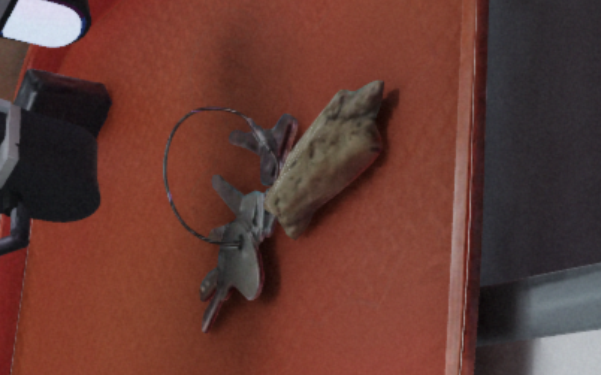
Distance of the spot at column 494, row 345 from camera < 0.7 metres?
yes
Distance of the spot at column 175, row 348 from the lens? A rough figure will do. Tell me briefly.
I'd say 0.50 metres.
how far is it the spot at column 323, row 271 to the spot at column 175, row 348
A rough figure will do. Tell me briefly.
0.11 metres
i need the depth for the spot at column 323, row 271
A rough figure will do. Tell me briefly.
That's 0.42 metres.
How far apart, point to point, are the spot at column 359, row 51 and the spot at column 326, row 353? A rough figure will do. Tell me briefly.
Estimated: 0.10 metres.
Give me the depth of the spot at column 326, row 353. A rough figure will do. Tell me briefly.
I'd estimate 0.41 metres.
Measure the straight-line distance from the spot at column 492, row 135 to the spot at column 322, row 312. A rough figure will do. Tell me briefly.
0.09 metres
